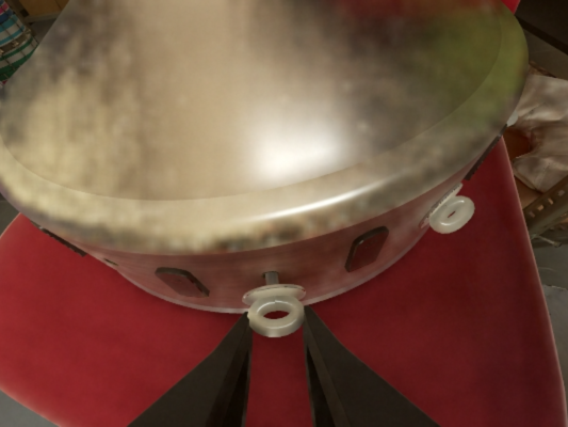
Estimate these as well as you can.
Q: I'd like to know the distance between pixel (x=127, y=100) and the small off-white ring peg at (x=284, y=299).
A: 10.2 cm.
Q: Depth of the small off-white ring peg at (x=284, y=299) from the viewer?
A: 10.2 cm.
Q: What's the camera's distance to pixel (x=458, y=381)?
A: 13.2 cm.
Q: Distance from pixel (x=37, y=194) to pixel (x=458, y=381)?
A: 21.4 cm.
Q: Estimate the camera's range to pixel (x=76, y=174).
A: 9.4 cm.
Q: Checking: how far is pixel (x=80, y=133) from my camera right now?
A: 9.7 cm.
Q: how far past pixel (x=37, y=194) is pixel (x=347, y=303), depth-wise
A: 6.3 cm.
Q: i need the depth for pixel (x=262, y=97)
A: 9.1 cm.
